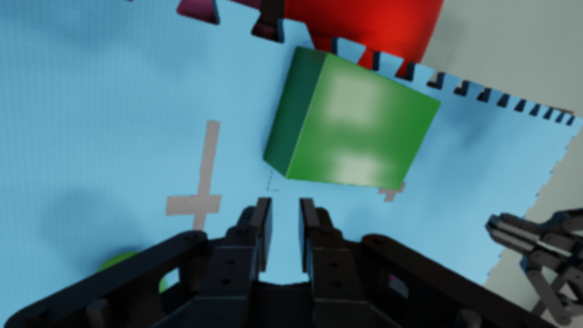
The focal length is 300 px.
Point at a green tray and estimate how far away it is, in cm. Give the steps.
Pixel: (338, 117)
Edges: (335, 183), (369, 69)
Apparent size = √((369 − 335)² + (183 − 69)²) = 119 px
Physical size ≈ 10.3 cm
Depth = focal length × physical size ÷ apparent size = 300 × 10.3 ÷ 119 = 26.0 cm
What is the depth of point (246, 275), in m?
0.079
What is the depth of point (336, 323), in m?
0.060
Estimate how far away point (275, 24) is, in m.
0.314
